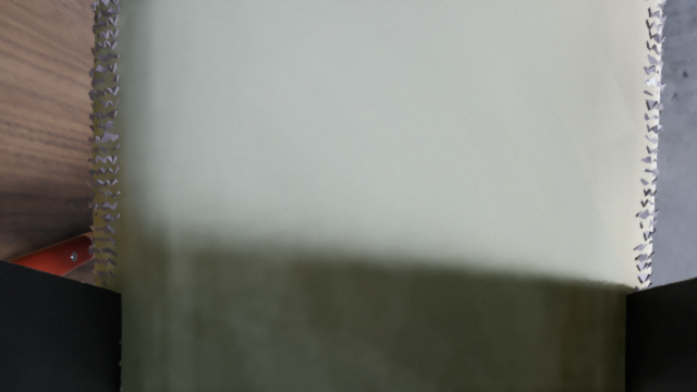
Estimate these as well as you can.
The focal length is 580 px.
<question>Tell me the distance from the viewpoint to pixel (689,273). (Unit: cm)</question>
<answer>87.1 cm</answer>
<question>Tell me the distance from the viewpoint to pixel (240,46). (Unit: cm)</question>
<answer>6.9 cm</answer>
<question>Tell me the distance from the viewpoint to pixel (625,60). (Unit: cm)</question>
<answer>7.0 cm</answer>
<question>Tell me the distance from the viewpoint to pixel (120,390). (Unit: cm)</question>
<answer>7.1 cm</answer>
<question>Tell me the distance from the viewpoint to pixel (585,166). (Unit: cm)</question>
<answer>7.0 cm</answer>
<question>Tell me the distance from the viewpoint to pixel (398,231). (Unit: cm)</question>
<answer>7.0 cm</answer>
